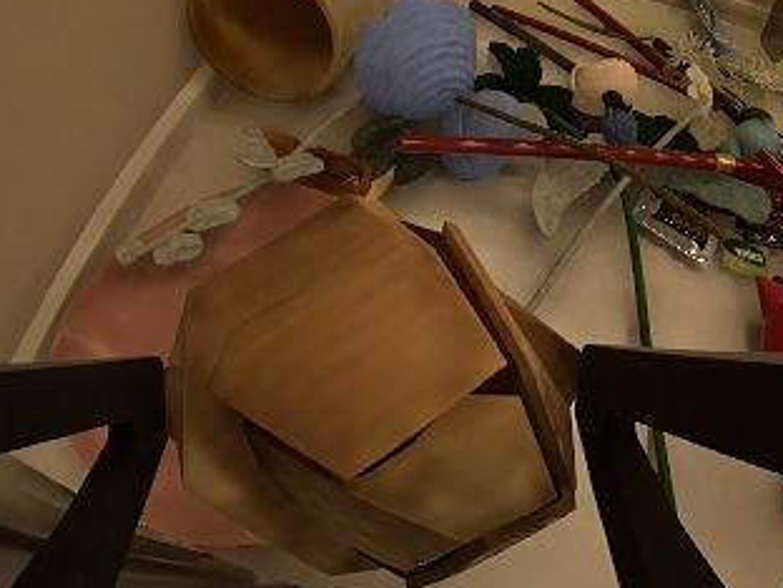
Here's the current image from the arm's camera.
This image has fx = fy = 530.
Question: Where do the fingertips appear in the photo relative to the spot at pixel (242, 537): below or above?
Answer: above

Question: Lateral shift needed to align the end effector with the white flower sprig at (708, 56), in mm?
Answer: right 206

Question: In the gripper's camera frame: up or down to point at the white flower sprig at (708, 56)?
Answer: up

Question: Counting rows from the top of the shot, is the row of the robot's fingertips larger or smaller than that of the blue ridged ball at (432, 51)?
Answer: larger

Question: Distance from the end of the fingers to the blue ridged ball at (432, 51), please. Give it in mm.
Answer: 183

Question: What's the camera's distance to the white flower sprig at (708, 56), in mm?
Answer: 303

